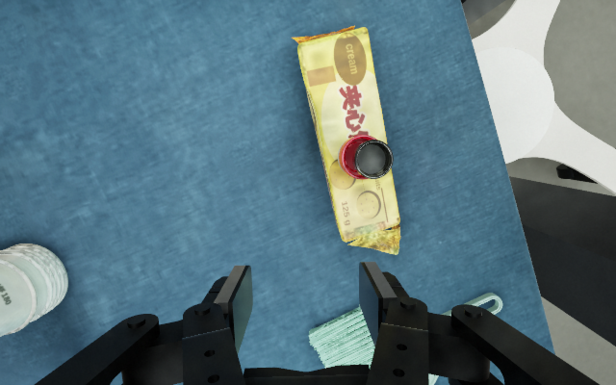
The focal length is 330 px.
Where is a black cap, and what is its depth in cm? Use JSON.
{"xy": [370, 160], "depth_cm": 23.8}
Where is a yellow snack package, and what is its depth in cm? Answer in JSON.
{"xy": [341, 114], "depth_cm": 25.6}
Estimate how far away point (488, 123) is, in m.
0.304
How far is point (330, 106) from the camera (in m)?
0.255
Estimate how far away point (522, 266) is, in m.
0.328
